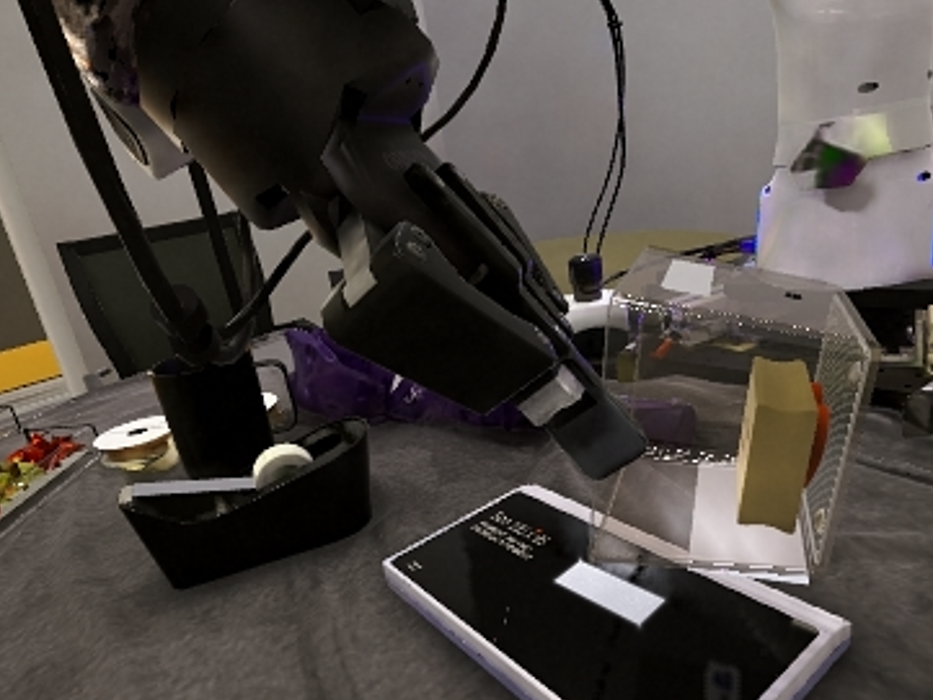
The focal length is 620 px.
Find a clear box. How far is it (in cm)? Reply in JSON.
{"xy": [740, 484], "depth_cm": 19.1}
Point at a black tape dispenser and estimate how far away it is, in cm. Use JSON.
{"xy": [337, 497], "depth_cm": 40.2}
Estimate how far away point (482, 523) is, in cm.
37.2
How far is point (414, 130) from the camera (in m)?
0.208
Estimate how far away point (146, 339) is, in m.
1.535
